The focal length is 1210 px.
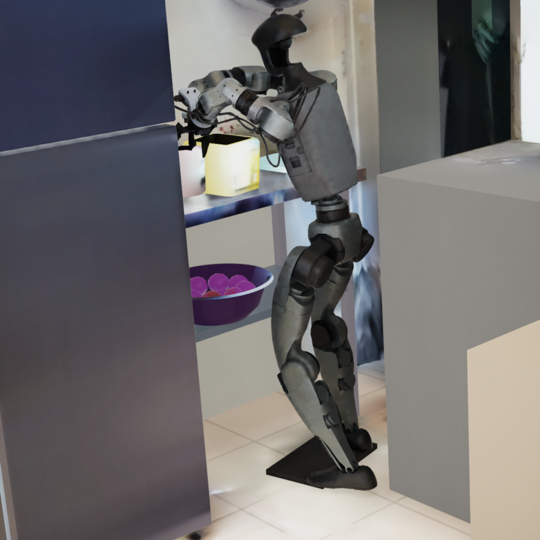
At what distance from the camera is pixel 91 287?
2751mm

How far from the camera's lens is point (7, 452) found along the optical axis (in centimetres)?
269.7

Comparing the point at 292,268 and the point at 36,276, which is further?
the point at 292,268

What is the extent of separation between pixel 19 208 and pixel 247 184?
0.892 meters

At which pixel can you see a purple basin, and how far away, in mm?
(225, 298), 3287 mm

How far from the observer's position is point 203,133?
307.3 cm

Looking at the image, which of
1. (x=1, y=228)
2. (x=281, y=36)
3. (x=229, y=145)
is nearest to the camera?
(x=1, y=228)

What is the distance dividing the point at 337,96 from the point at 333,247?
1.305 feet

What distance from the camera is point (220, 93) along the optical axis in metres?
2.893

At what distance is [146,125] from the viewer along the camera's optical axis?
9.069ft

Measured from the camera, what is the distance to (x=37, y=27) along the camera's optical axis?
2.556 metres

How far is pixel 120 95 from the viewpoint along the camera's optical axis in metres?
2.706

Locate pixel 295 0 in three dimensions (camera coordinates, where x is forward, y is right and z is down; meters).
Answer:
(3.563, 0.075, -0.792)

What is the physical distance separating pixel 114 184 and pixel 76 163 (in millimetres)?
109

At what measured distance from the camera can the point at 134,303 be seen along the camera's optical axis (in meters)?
2.828

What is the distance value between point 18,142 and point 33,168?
0.068m

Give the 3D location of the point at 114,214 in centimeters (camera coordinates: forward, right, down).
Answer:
(275.2, -35.3, -12.6)

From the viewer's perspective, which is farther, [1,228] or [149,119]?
[149,119]
